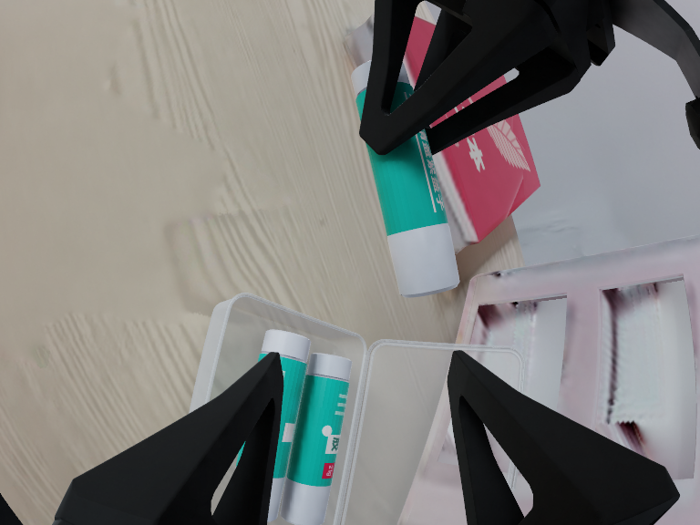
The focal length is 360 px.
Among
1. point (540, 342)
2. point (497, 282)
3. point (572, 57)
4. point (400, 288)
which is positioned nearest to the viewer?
point (572, 57)

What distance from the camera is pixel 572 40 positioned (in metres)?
0.088

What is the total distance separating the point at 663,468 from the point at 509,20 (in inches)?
4.12

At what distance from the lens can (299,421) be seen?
179 mm

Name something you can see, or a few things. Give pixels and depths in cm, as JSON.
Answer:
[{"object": "green glue stick", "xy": [422, 201], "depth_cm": 13.0}]

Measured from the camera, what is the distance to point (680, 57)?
6.8 cm

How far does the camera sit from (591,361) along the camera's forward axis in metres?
0.206

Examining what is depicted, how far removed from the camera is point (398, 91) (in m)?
0.130

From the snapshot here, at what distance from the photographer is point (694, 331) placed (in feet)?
0.519

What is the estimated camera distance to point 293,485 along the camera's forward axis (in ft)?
0.535

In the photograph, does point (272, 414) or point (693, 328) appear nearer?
point (272, 414)

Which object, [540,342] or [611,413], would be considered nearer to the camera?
[611,413]

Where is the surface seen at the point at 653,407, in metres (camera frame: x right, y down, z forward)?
(0.200, 0.096, 0.166)

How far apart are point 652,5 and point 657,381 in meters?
0.228

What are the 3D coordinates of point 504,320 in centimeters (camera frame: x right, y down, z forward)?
(14.0, 5.2, 30.5)

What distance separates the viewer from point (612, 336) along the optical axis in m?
0.221

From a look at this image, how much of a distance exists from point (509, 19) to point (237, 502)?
14.7 centimetres

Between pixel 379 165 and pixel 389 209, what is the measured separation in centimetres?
1.7
